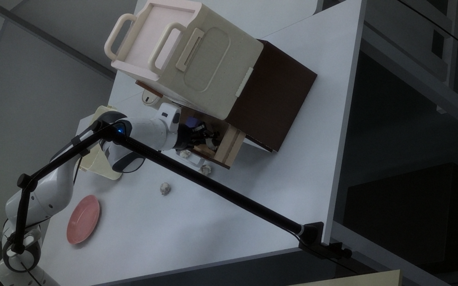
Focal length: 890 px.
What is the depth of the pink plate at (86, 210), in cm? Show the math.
True span ≈ 19.8 cm
Edges: (71, 243), (95, 196)
Span in the image = √((95 − 71)² + (243 − 196)²) = 53 px
Distance from the camera = focal length × true span ÷ span in the image = 890 × 19.8 ÷ 53 = 332.5 cm
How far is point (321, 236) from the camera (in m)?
2.325
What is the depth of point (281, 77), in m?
2.591
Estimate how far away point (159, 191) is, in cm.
306.2
